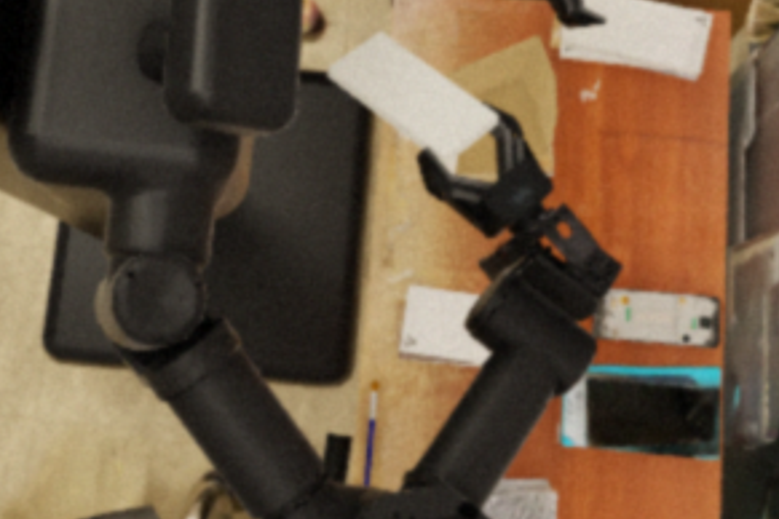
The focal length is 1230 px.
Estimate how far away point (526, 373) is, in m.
1.215
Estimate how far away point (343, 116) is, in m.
2.256
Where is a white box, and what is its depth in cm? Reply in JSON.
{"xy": [437, 116], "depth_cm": 133.6}
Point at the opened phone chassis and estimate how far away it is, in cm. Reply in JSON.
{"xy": [665, 317], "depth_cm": 157.9}
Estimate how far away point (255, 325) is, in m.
2.177
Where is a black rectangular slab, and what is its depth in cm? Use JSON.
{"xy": [689, 407], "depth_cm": 149.6}
